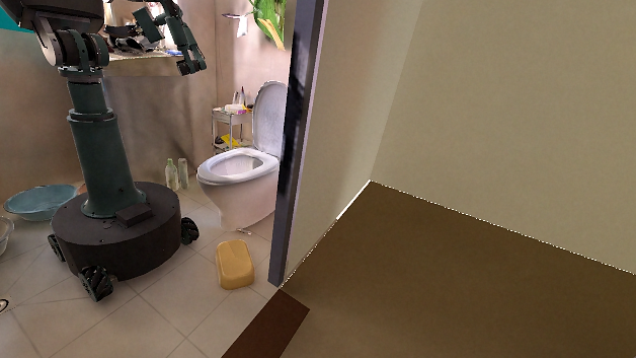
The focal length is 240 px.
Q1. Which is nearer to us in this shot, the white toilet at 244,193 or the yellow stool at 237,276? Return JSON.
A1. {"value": "yellow stool"}

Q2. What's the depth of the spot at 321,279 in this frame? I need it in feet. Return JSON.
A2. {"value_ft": 4.0}

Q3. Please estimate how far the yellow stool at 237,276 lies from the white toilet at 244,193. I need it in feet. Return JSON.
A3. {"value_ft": 1.3}

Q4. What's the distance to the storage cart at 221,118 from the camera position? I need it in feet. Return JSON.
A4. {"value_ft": 4.9}

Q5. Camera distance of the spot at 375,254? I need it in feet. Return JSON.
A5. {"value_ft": 4.8}

